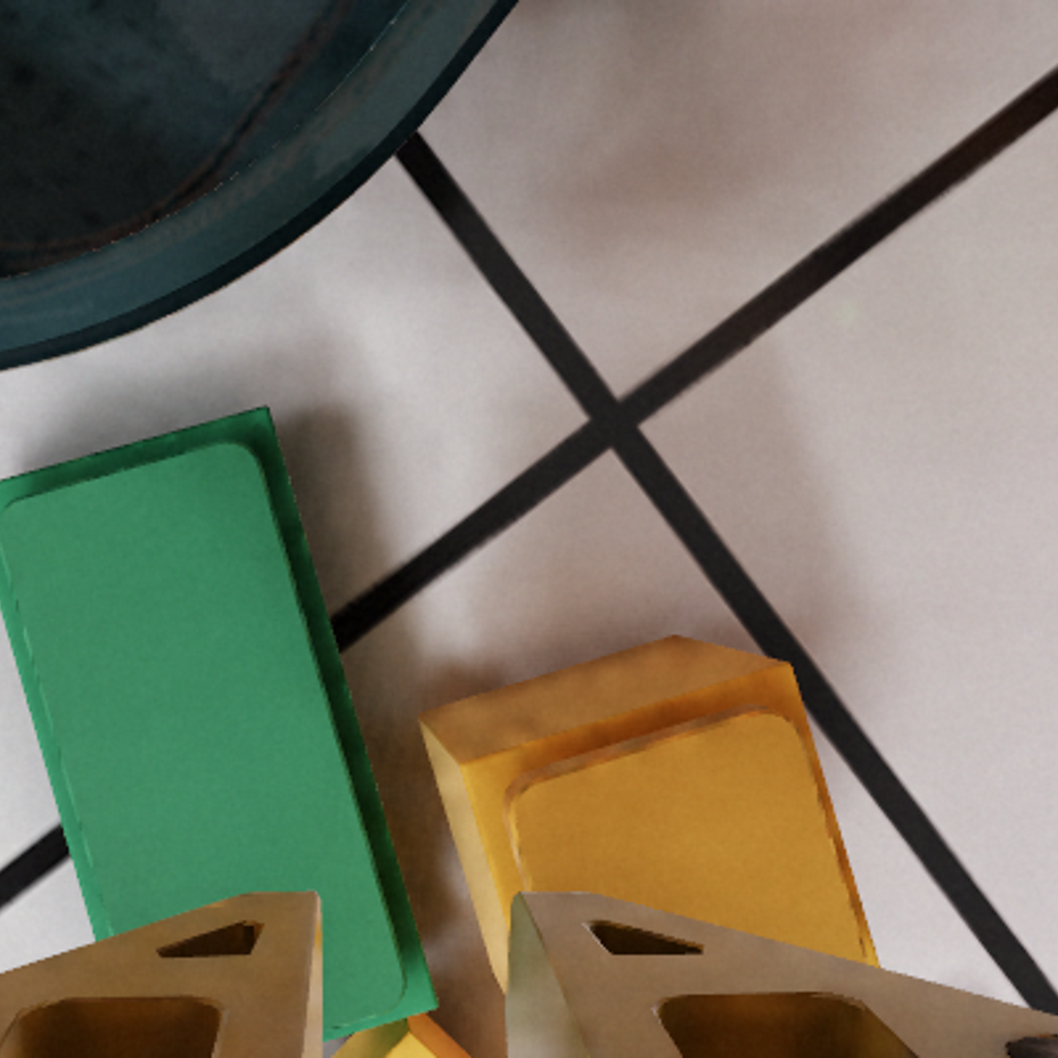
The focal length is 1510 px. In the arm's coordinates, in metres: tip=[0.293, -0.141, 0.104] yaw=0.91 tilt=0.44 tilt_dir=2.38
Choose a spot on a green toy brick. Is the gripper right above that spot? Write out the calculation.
Green toy brick: pixel (194, 564)
Spot straight below the gripper: (364, 821)
Offset right in the image ≈ -0.017 m
Offset up in the image ≈ 0.026 m
Image right, in the arm's axes = (cos(yaw), sin(yaw)) = (cos(0.91), sin(0.91)) = (0.614, 0.790)
Image up, in the arm's axes = (-sin(yaw), cos(yaw)) = (-0.790, 0.614)
Move = offset right * image right + offset up * image up = -0.017 * (0.614, 0.790) + 0.026 * (-0.790, 0.614) = (-0.031, 0.003) m
Target = tip + move = (0.293, -0.141) + (-0.031, 0.003) = (0.262, -0.138) m
Length of the move = sqrt((-0.031)^2 + 0.003^2) = 0.031 m
Lined up (within 0.02 m)? 0.031 >= 0.02, so no
